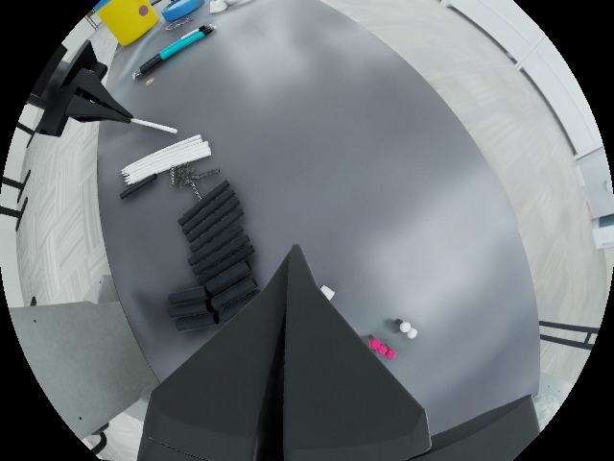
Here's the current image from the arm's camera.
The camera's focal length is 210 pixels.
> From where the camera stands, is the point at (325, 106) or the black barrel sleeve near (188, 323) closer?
black barrel sleeve near (188, 323)
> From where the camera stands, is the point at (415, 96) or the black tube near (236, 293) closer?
black tube near (236, 293)
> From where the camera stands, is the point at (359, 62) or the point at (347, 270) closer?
point at (347, 270)
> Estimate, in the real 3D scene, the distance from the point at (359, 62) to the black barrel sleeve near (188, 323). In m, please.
0.289
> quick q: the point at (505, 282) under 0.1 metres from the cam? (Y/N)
N.
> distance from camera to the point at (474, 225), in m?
0.148
